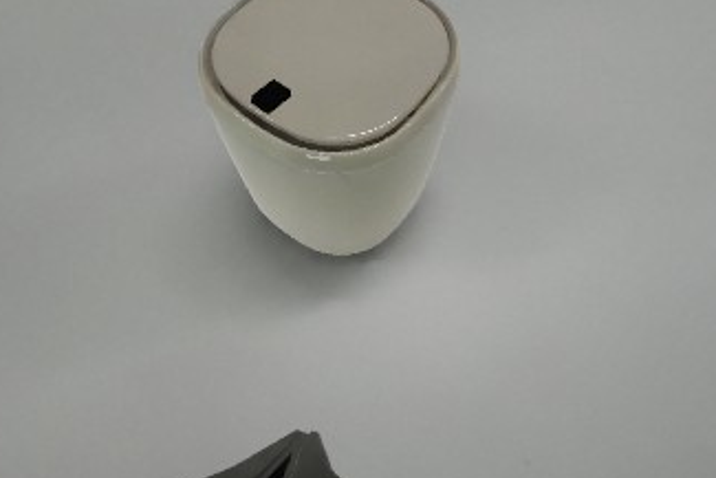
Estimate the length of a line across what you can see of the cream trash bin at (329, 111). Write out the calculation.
True size ~ 14.3 cm
Opposite edges: (203, 38), (436, 155)
Apparent size = sqrt((436 - 203)**2 + (155 - 38)**2) = 261 px
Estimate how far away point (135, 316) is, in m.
0.321
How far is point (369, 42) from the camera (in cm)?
24.0
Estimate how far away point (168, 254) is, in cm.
34.1
